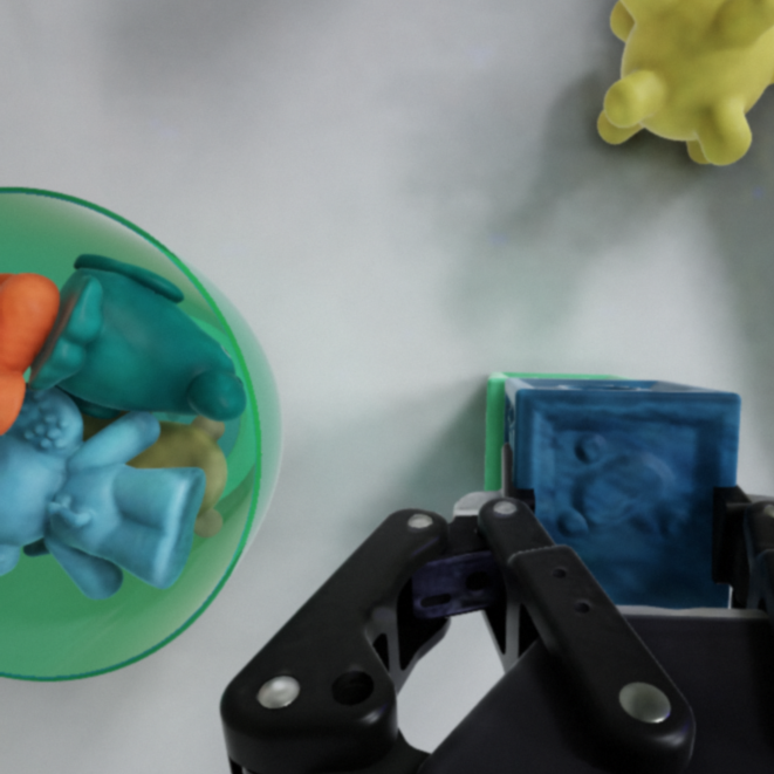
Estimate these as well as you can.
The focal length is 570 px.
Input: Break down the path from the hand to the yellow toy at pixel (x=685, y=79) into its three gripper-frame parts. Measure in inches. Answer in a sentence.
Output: Go 1.1 inches right, 4.4 inches up and 2.1 inches forward.
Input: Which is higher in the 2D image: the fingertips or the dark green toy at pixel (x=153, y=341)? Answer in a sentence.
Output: The dark green toy at pixel (x=153, y=341) is higher in the 2D image.
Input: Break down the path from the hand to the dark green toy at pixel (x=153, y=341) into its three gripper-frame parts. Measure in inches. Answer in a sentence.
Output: Go 5.7 inches left, 1.2 inches up and 0.9 inches forward.
